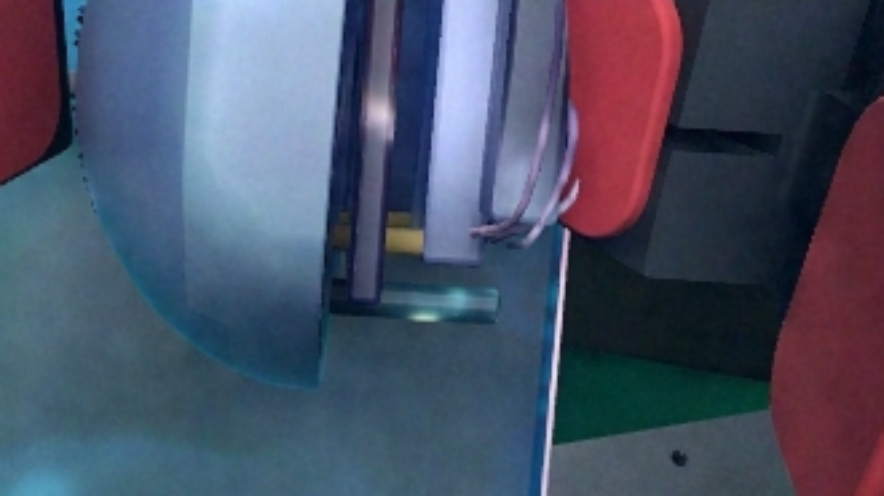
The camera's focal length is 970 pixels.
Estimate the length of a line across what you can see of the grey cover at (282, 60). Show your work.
True span ~ 6.6 cm
Endpoints: (77, 48), (570, 78)
Apparent span = sqrt((570 - 77)**2 + (78 - 48)**2) = 494 px
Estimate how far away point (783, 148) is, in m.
0.12
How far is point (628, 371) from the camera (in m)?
1.03
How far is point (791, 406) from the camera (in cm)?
9.0
